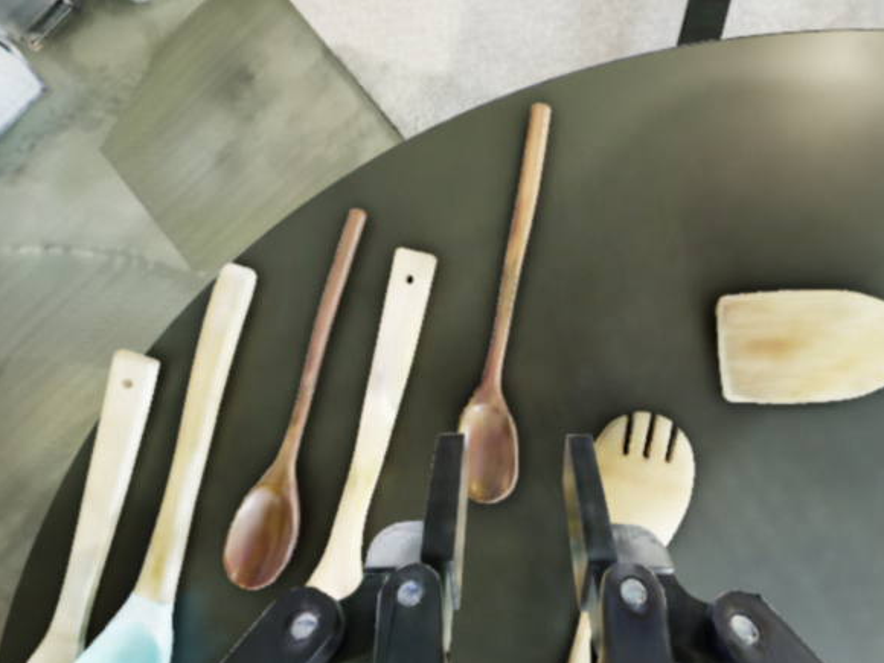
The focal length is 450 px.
> Along the hand's up/down axis, how far is the teal headed spoon at <142, 660> from the gripper's pointing line, in cm?
down 23.4 cm
> Tell me how to nudge the arm so it's aiming right at the wooden spoon at <98, 500>. (in cm)
left 26.0 cm, then down 14.4 cm
> Work out where to send the fingers, relative to themselves, to reach the dark wooden spoon at <252, 547>. (in cm)
left 15.8 cm, then down 16.2 cm, then forward 7.0 cm
> What's the straight-line gap from fingertip to the reddish-brown spoon at <486, 406>, in cm?
13.1 cm
> Give the distance from the end effector fingertips to the surface at <627, 154>. (in cm)
19.6 cm
> Tell me the gap between the fingertips and the surface at <796, 502>. (in cm)
21.1 cm
